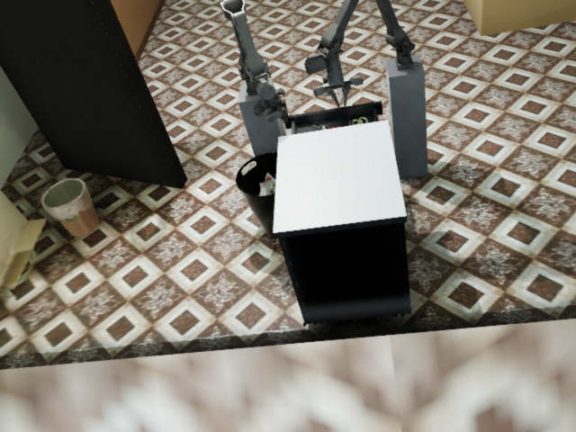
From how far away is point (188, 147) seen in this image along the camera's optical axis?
3052mm

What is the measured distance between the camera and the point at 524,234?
216.8 cm

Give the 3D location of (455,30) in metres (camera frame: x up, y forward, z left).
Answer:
(1.164, 3.407, -1.052)

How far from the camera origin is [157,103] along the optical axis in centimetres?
346.8

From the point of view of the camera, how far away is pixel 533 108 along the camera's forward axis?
2.709m

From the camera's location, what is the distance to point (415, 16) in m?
3.638

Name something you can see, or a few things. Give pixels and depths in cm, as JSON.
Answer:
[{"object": "black drawer", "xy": [343, 118], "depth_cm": 213.9}]

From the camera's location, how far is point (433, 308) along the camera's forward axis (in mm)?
2009

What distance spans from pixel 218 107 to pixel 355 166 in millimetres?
1692

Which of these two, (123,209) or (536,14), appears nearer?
(123,209)

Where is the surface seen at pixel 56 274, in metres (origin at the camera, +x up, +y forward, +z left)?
(-0.274, 2.525, 1.076)

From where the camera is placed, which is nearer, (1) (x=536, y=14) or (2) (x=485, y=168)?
(2) (x=485, y=168)

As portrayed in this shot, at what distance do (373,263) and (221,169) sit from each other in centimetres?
130.5

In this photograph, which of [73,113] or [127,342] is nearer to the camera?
[127,342]

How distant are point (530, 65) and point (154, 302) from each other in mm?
2338

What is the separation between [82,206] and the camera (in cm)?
256.9

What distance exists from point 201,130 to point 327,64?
1.304 metres

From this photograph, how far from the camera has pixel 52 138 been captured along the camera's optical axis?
116.61 inches
